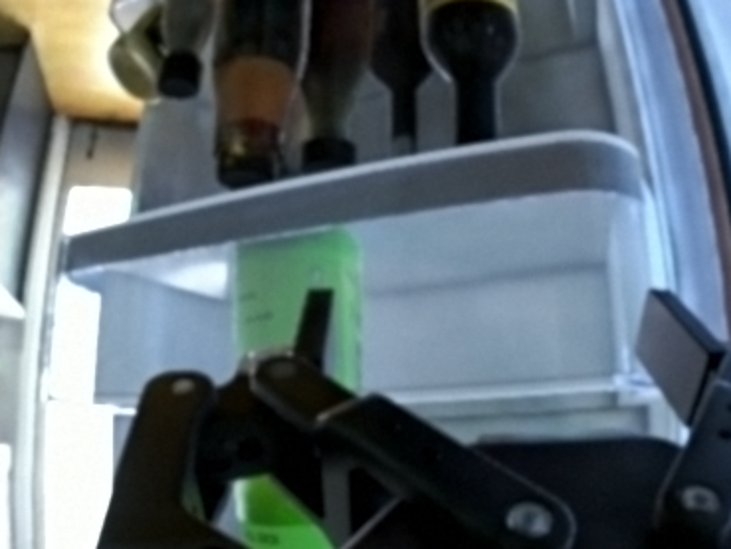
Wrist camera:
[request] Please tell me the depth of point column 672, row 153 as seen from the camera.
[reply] 12.8 inches or so.
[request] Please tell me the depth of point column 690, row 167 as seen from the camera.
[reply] 12.6 inches or so.
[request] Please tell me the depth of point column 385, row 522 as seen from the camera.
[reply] 3.1 inches or so.
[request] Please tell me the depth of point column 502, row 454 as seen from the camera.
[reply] 3.7 inches or so.
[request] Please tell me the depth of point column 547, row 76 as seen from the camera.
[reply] 17.3 inches or so.
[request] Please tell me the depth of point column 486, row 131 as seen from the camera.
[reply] 13.7 inches or so.
